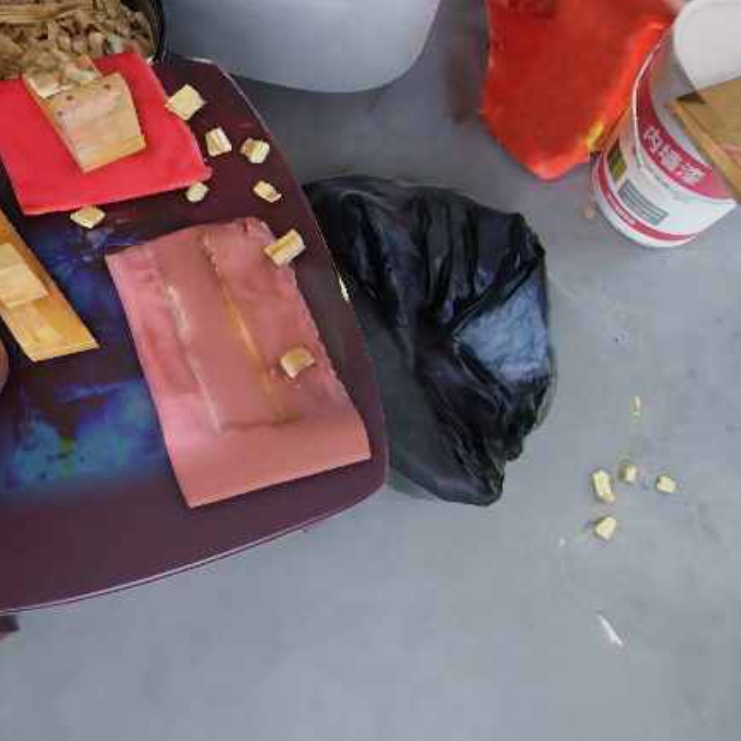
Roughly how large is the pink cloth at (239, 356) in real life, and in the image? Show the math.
Physical span ≈ 24.8 cm
Edges: (196, 224), (280, 481)
Span in pixels = √((280 − 196)² + (481 − 224)²) = 270 px
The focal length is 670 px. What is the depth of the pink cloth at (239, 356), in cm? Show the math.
Depth = focal length × physical span / span in pixels = 670 × 24.8 / 270 = 61.5 cm
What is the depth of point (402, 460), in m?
0.872
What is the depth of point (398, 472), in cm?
88.5
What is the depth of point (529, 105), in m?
1.305
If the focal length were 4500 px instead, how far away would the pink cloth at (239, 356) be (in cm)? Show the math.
Depth = focal length × physical span / span in pixels = 4500 × 24.8 / 270 = 413.3 cm
